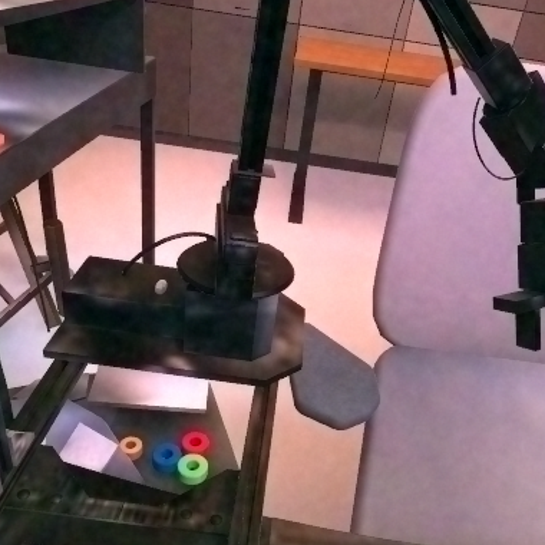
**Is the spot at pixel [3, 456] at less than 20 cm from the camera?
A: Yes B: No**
B

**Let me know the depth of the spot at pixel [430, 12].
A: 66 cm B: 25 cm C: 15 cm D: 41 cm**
D

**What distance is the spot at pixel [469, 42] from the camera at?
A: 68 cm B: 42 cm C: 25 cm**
B

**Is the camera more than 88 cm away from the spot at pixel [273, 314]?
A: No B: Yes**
A

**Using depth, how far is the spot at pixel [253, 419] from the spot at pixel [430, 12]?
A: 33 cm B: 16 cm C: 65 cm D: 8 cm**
A

